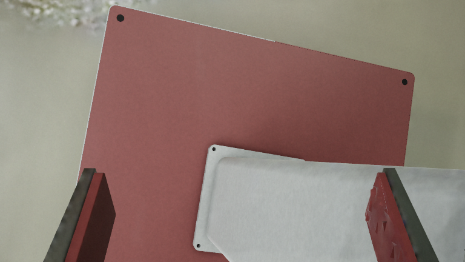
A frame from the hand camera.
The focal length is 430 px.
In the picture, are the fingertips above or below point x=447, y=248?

above

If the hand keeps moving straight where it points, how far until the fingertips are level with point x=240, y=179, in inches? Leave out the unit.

11.5

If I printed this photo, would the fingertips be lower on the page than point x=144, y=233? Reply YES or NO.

NO

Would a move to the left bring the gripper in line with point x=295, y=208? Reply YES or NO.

NO

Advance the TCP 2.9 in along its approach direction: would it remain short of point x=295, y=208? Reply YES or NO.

YES

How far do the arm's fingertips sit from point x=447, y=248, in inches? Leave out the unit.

4.5

